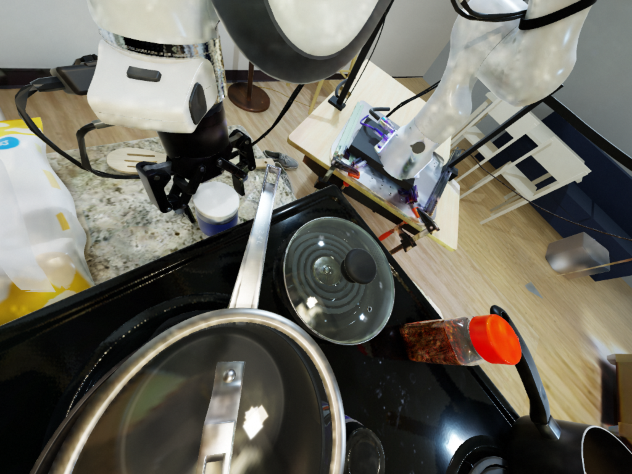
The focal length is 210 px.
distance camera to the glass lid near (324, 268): 0.302 m
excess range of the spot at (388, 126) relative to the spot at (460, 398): 0.320 m
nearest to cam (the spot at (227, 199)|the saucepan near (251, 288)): the saucepan near (251, 288)
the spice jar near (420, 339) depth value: 0.323 m
